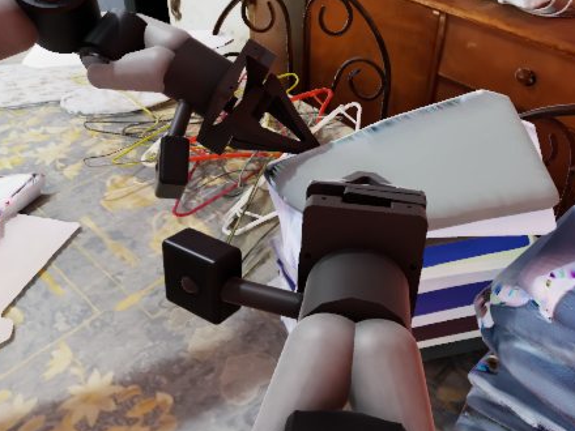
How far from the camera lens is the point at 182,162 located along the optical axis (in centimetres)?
43.7

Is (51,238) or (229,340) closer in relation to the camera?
(229,340)

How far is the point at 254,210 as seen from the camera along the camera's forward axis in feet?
2.60

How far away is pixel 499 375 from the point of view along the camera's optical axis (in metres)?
0.48

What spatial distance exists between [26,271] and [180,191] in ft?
1.17

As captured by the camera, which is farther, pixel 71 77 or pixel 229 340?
pixel 71 77

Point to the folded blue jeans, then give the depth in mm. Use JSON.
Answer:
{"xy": [505, 291], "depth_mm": 438}

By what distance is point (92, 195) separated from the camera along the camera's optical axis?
0.82 meters

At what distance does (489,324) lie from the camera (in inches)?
18.00

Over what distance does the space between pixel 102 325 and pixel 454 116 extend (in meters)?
0.45

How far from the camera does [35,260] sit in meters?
0.71

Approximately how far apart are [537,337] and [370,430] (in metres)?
0.25

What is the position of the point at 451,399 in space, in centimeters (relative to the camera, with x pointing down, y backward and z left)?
(19.5, -57.0, -17.5)

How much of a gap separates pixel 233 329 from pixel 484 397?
28.6cm

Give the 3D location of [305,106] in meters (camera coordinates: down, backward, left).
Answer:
(-0.204, -1.012, -0.034)

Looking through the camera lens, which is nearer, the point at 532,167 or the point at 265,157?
the point at 532,167

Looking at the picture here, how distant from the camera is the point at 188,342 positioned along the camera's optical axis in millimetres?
626

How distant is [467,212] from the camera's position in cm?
40.1
